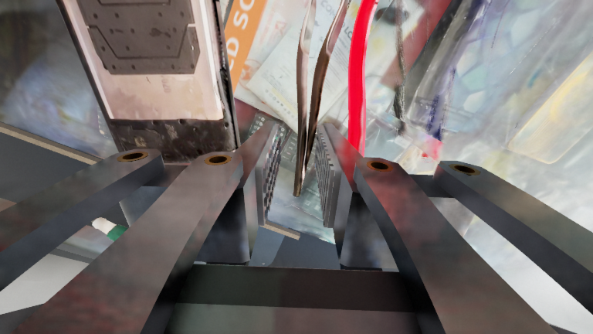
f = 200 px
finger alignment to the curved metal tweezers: 0.2 centimetres to the right, 4.0 centimetres up
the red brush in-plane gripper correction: 2.9 centimetres to the right, 5.3 centimetres up
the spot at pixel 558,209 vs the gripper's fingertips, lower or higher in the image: lower
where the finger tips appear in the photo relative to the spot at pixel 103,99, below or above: below
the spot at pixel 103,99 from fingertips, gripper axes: 10.2 centimetres to the left, 2.3 centimetres up, 0.6 centimetres forward
